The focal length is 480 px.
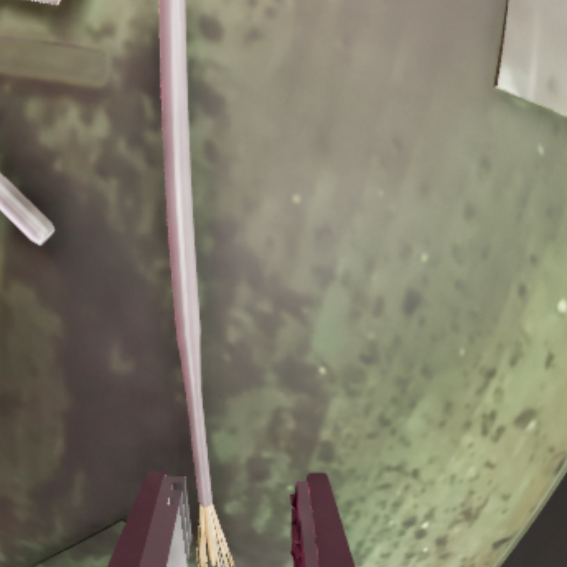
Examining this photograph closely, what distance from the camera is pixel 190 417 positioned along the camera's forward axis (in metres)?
0.096

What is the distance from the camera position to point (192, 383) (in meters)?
0.094

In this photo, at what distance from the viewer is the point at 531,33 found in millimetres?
81

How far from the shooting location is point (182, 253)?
0.283 feet

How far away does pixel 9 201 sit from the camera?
0.262ft

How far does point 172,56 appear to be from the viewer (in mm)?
77

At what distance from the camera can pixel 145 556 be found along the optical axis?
0.060m

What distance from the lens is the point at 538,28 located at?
0.081 meters

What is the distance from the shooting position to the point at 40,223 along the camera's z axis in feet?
0.269
